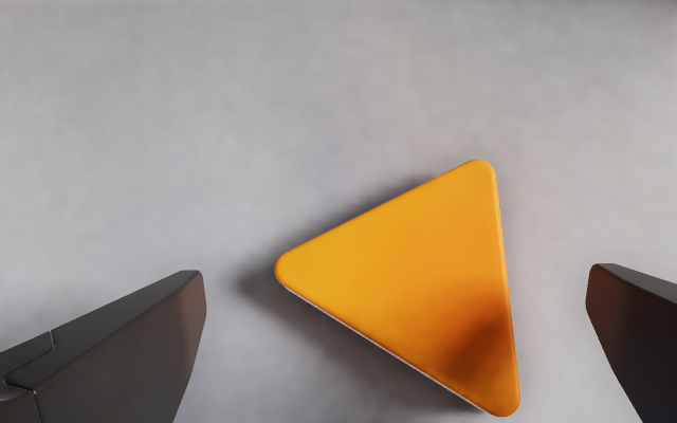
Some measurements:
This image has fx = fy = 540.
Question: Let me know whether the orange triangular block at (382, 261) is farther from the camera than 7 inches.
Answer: no

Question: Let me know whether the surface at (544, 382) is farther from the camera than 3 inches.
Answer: yes

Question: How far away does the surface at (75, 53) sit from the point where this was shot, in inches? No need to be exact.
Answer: 6

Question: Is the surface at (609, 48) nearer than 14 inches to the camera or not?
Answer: yes

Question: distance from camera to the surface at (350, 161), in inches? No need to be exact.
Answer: 6

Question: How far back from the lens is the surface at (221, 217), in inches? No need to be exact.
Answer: 6

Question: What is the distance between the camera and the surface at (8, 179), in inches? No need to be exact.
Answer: 6

